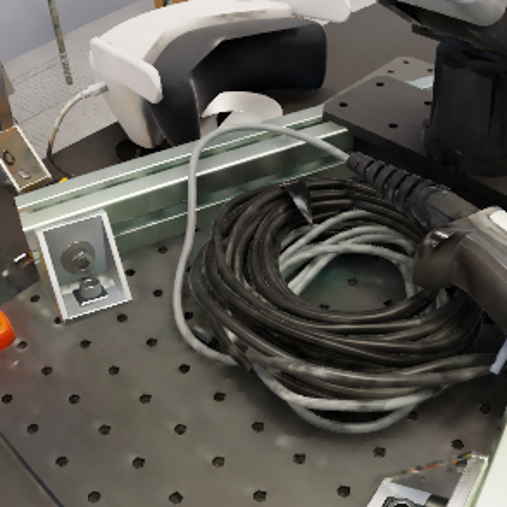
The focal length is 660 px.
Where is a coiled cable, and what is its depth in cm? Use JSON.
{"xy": [375, 230], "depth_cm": 35.0}
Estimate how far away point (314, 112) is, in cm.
41.7
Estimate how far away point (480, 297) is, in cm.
25.4
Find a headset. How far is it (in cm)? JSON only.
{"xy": [143, 75], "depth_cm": 40.5}
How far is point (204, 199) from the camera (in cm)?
40.1
